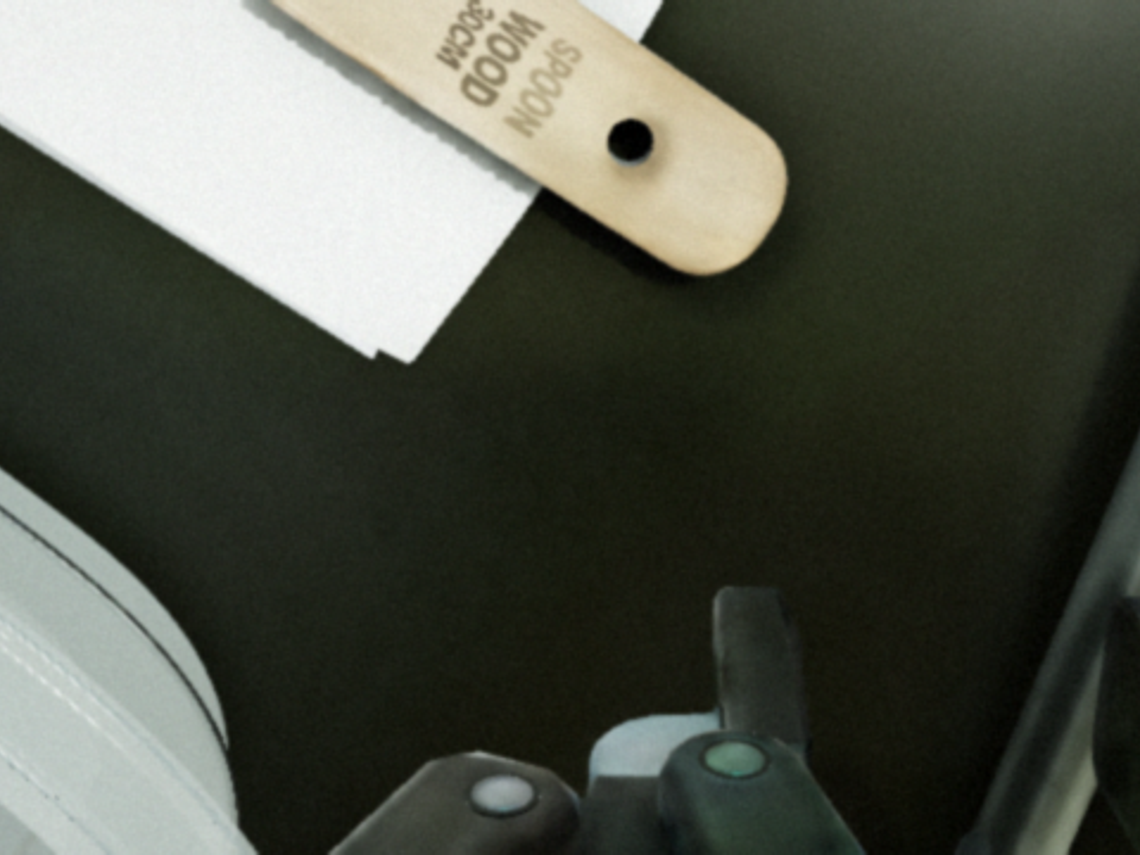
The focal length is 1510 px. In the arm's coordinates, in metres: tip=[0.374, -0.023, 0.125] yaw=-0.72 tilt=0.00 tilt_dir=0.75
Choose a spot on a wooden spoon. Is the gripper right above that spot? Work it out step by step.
Wooden spoon: pixel (514, 103)
Where the gripper would land: (866, 513)
Offset right in the image ≈ -0.050 m
Offset up in the image ≈ 0.059 m
Image right, in the arm's axes = (cos(yaw), sin(yaw)) = (cos(-0.72), sin(-0.72)) = (0.752, -0.659)
Image up, in the arm's axes = (-sin(yaw), cos(yaw)) = (0.659, 0.752)
Move = offset right × image right + offset up × image up = -0.050 × (0.752, -0.659) + 0.059 × (0.659, 0.752) = (0.001, 0.077) m
New position = tip + move = (0.374, -0.023) + (0.001, 0.077) = (0.375, 0.054) m
Distance to move = √(0.001² + 0.077²) = 0.077 m
Lined up (within 0.02 m)? 0.077 ≥ 0.02, so no
